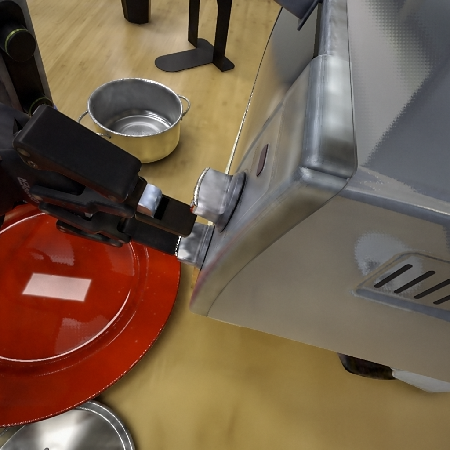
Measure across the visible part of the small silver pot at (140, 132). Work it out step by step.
True size ~ 12.5 cm
Opposite edges: (94, 89), (178, 139)
Size in pixels = sqrt((178 - 94)**2 + (139 - 89)**2) = 98 px
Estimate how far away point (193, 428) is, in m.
0.257
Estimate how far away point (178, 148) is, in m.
0.436
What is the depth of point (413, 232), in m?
0.107
